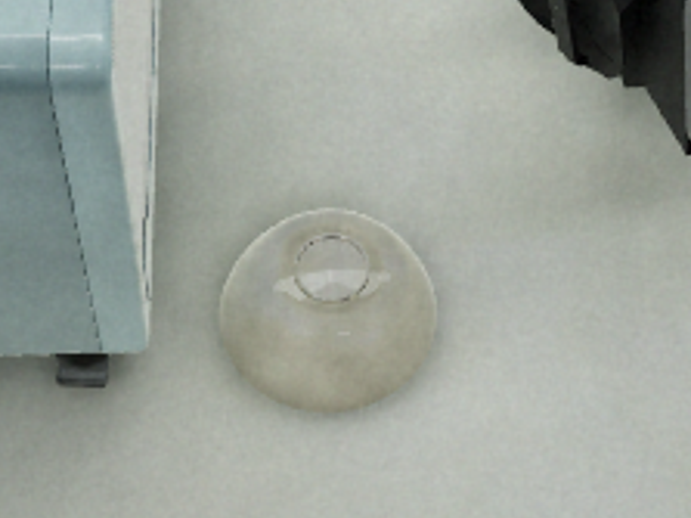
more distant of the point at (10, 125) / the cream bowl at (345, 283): cream bowl at (345, 283)
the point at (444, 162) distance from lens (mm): 696
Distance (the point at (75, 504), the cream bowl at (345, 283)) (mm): 122
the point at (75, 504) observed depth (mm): 622
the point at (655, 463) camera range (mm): 635
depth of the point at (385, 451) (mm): 634
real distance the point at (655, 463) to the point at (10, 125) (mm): 278
